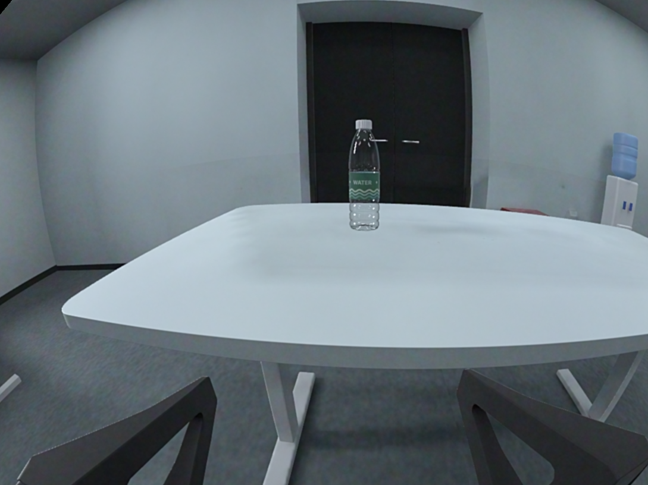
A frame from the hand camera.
Query: What's the spacing between the jaw tips and pixel 421,260?
A. 65.8 centimetres B. 35.5 centimetres C. 19.2 centimetres
Result: B
Query: What's the spacing between the jaw tips and pixel 567,354?
A. 162.6 centimetres B. 48.5 centimetres C. 88.8 centimetres D. 26.5 centimetres
Result: D
Query: What's the spacing between the jaw tips and pixel 470,337?
A. 35.0 centimetres B. 18.5 centimetres
Result: B
